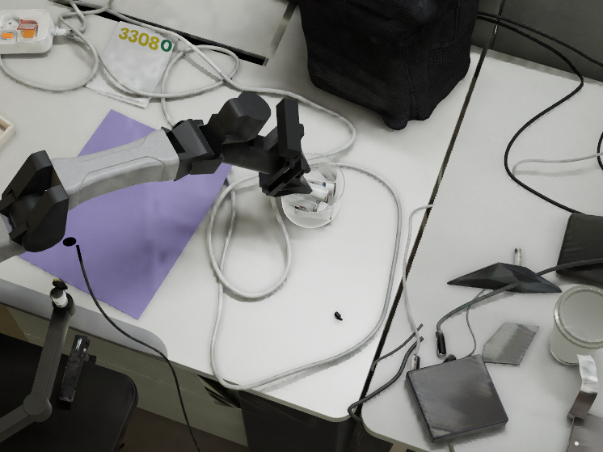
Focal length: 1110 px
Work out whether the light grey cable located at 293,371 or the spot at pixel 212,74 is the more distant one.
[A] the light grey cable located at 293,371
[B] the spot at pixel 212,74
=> B
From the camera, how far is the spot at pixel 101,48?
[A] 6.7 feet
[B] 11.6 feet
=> A
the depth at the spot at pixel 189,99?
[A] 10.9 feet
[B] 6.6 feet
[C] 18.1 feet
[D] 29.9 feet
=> B
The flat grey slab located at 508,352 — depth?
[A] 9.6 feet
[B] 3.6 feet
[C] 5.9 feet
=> C
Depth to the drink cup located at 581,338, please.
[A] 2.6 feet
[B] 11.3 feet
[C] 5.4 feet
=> C
